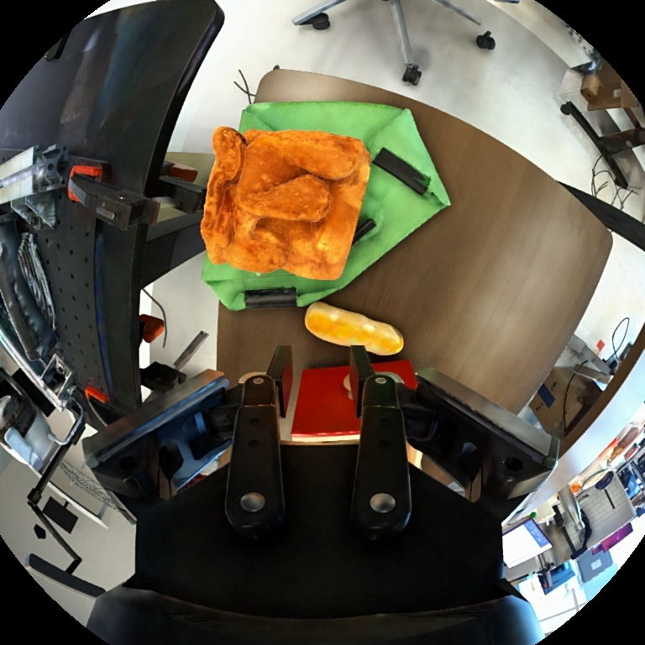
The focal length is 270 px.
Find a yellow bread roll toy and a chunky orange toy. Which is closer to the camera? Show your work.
Yellow bread roll toy: pixel (329, 327), depth ≈ 24.3 cm
Chunky orange toy: pixel (291, 229), depth ≈ 17.9 cm
Compare the depths: 17.9 < 24.3
Closer: chunky orange toy
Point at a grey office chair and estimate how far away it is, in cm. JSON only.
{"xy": [411, 76], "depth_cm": 56.7}
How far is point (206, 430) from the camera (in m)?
0.093
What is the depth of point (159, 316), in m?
1.121
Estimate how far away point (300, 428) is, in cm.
21.0
